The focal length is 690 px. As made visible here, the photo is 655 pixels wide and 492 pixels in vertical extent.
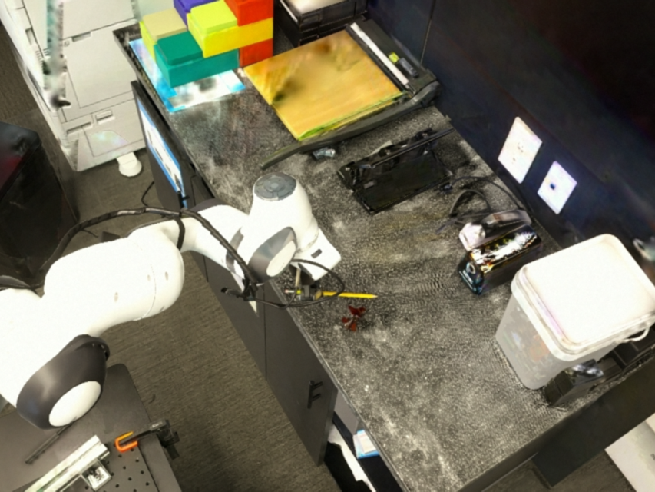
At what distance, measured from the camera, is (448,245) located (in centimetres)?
158.5

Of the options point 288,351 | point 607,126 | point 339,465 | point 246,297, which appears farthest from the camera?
point 339,465

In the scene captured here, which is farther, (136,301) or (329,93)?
(329,93)

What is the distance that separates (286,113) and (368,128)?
0.209 metres

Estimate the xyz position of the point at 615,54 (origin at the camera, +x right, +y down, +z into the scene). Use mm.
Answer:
(522, -347, 1231)

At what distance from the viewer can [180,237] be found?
1.088 meters

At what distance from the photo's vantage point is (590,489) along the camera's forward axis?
215.6 centimetres

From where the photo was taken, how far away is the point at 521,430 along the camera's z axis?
1.358 m

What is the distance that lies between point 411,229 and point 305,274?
41.6cm

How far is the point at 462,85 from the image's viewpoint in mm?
1675

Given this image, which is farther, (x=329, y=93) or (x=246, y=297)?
(x=329, y=93)

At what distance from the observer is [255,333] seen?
2.007 meters

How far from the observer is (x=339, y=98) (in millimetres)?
1743

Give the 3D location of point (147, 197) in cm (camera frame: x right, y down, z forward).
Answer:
(-68.8, -18.4, 265.5)

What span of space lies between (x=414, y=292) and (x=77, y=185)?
65.46 inches

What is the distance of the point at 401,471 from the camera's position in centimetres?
130.1

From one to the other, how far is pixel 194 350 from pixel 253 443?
380 mm

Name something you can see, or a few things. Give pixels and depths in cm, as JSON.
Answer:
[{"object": "black electric pencil sharpener", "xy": [489, 267], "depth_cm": 144.1}, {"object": "red toy brick", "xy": [258, 53], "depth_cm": 184.3}, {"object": "colorful toy building blocks", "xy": [176, 49], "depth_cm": 174.5}, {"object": "dark cable", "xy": [442, 227], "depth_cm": 151.3}]
